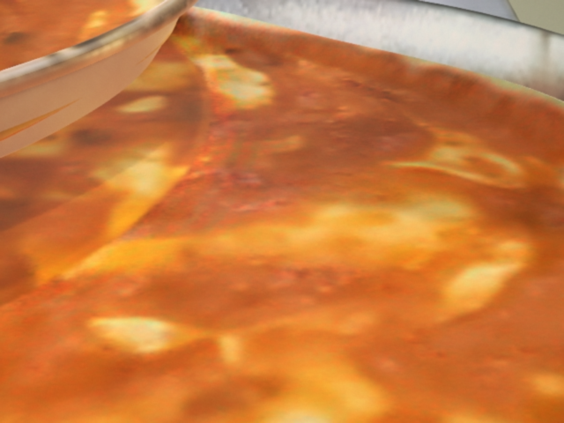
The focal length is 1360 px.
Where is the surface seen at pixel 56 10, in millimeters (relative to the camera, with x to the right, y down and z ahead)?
(-62, -55, 373)

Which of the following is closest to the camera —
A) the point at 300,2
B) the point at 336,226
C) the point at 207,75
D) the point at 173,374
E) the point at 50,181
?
the point at 173,374

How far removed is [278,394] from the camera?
0.22 metres

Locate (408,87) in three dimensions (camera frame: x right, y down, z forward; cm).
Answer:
(3.5, -3.4, 37.5)

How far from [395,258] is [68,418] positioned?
8.3cm

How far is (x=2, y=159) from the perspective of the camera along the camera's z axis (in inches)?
12.84

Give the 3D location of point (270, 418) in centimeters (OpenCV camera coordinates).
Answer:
(-0.2, 3.3, 21.7)

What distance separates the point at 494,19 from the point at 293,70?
0.06 m

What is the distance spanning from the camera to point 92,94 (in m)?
0.30

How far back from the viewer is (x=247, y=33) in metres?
0.41

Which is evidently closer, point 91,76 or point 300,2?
point 91,76

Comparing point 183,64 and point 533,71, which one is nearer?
point 533,71

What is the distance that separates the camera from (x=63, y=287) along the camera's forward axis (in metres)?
0.26

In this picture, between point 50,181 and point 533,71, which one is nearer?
point 50,181

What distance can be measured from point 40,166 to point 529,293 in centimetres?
12.5

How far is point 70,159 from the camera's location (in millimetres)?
325

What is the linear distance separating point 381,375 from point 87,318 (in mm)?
57

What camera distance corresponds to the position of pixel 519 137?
33.7 centimetres

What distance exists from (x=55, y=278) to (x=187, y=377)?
47mm

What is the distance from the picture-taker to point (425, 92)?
37.0 cm

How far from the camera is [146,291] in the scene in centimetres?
25.9

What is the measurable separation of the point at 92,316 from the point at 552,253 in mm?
93

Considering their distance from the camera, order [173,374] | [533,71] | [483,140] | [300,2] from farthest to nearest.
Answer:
[300,2], [533,71], [483,140], [173,374]
